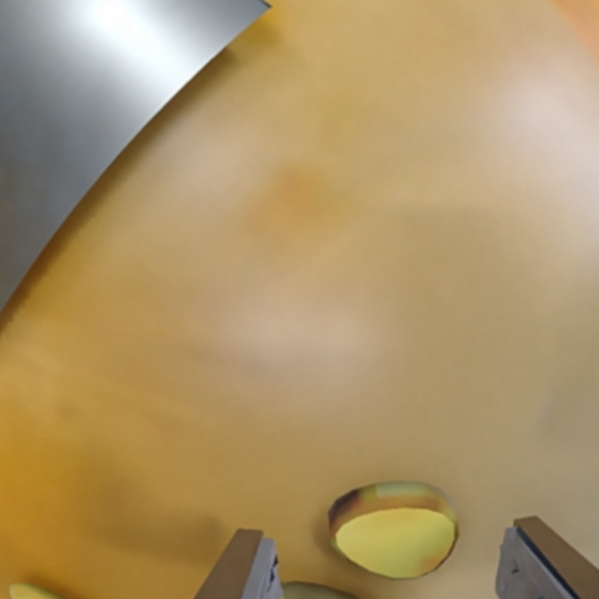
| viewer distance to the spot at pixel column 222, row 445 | 0.083 meters. |
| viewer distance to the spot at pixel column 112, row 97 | 0.076 meters. |
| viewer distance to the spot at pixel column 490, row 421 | 0.078 meters. |
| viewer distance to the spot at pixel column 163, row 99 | 0.075 meters. |
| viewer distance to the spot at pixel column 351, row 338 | 0.081 meters. |
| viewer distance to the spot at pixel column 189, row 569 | 0.084 meters. |
